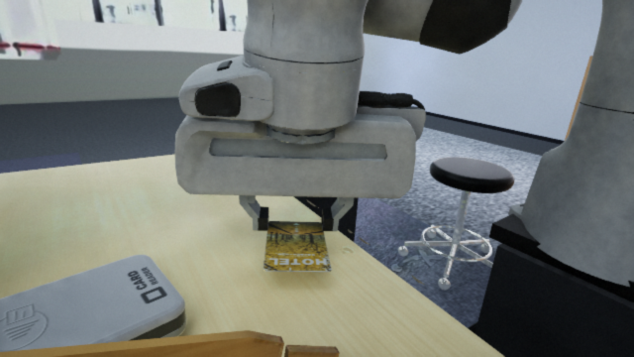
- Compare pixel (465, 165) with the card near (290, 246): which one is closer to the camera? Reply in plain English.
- The card near (290, 246).
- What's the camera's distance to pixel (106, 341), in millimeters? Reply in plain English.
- About 200 mm.
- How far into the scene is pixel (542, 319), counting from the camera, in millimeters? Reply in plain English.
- That's 347 mm.
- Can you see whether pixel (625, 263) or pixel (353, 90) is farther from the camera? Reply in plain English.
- Pixel (625, 263) is the farther one.
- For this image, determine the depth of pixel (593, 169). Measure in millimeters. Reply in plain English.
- 305 mm.
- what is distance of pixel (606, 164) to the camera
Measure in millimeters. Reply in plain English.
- Looks like 296 mm.
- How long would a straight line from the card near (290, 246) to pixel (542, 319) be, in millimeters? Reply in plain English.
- They're about 265 mm apart.
